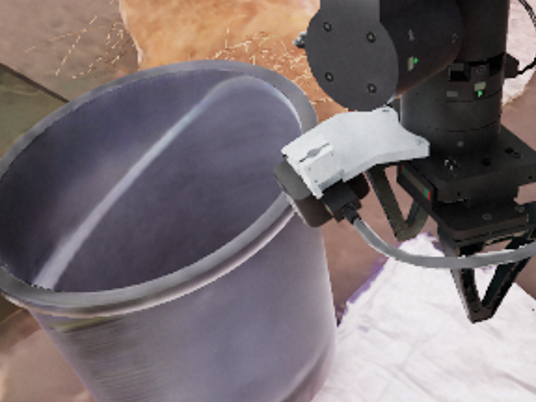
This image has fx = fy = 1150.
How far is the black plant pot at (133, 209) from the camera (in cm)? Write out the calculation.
Actual size ≈ 32.2 cm
Edges: (70, 100), (321, 388)
Apparent size = √((321 − 70)² + (388 − 100)²) = 382 px
Distance from the camera = focal length × actual size ÷ apparent size = 1150 × 32.2 ÷ 382 = 96.9 cm
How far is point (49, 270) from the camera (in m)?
0.967
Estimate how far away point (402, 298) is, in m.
1.041
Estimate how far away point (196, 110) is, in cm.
101.3
